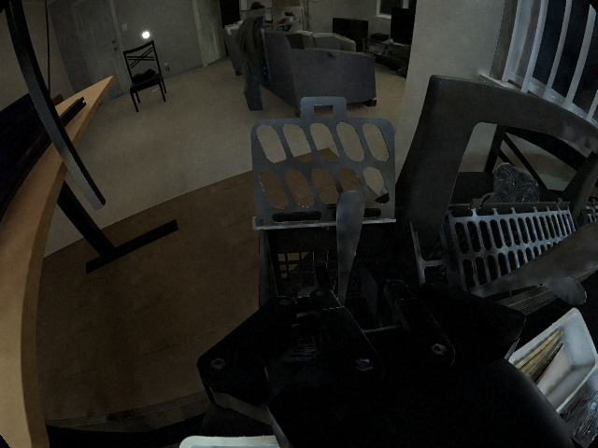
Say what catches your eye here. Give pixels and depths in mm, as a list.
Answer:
- grey basket [433,178]: 136 mm

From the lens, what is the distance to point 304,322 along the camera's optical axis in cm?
11.3

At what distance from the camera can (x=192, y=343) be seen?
2.954 ft

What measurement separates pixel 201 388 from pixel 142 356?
1.034 feet

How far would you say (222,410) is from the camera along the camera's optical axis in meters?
0.071

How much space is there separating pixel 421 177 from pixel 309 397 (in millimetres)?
128

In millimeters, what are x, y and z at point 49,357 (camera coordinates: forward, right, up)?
(738, -1346, -720)

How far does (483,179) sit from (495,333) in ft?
1.588

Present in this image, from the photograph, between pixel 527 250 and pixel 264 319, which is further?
pixel 527 250

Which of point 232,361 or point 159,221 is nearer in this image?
point 232,361

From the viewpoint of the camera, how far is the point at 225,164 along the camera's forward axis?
66.10 inches

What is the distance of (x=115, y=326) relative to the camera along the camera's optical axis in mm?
917

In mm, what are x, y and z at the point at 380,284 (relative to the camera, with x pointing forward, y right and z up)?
(129, 44, -33)

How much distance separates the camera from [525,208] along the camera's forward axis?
16.1cm

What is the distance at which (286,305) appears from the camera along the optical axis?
0.110 meters

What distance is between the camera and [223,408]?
71 mm

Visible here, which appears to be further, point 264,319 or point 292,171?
point 292,171

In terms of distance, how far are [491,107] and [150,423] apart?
123.8 cm
